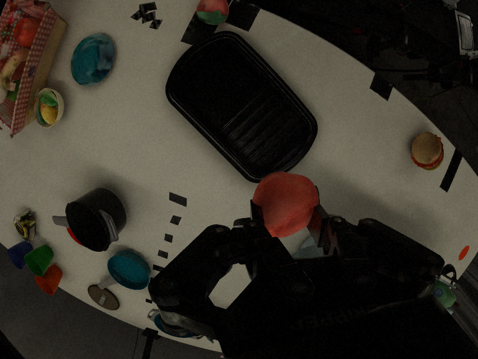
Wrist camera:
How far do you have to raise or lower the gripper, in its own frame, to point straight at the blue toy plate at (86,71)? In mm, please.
173 millimetres up.
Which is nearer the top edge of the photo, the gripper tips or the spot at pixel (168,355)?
The gripper tips.
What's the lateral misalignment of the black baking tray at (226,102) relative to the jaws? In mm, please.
55 millimetres to the left.
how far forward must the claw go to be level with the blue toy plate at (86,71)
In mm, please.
~219 millimetres.
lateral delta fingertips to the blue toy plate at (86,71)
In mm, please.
328 millimetres to the left.
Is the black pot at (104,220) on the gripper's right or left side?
Left.
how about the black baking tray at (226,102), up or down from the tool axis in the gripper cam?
Up.
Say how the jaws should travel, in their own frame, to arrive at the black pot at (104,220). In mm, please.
269 millimetres to the left, 98 millimetres down, 149 millimetres forward.
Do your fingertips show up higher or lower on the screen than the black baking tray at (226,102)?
Lower.
